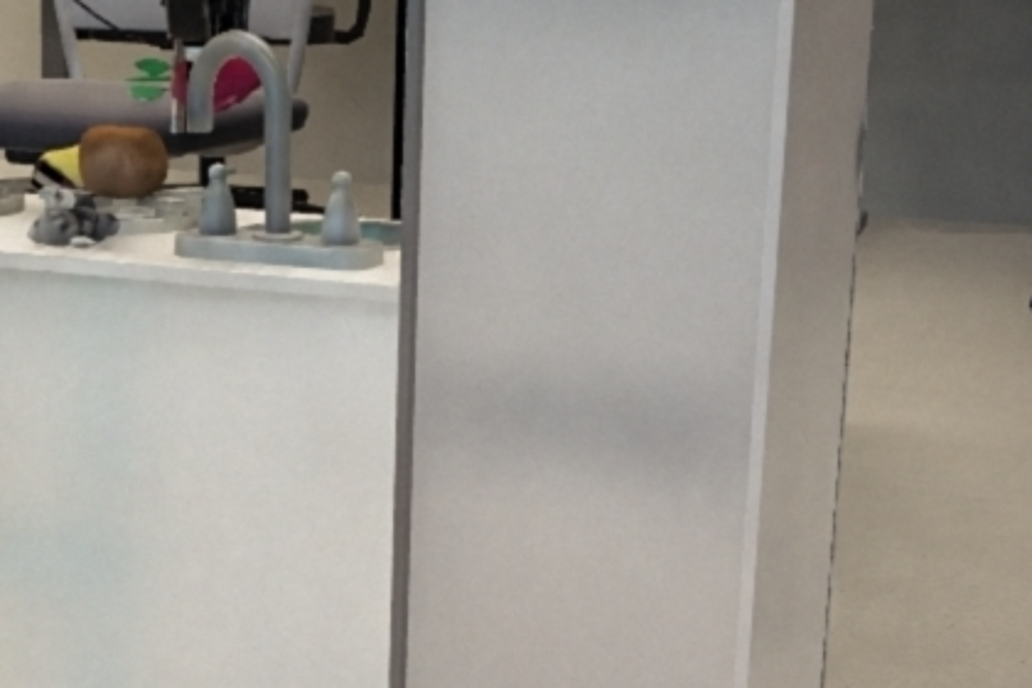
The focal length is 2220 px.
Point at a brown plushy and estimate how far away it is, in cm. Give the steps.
Location: (119, 156)
Edges: (78, 162), (169, 162)
Span in the image = 169 - 78 = 91 px
Actual span: about 7.4 cm
Distance from the camera = focal length * actual span / span in the image = 2220 * 7.4 / 91 = 180.5 cm
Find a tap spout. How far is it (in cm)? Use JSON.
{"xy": [278, 160], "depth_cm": 162.7}
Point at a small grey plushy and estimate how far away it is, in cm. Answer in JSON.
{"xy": [62, 222], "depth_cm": 168.8}
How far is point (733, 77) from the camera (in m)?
1.42
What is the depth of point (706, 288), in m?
1.46
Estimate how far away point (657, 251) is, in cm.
146.9
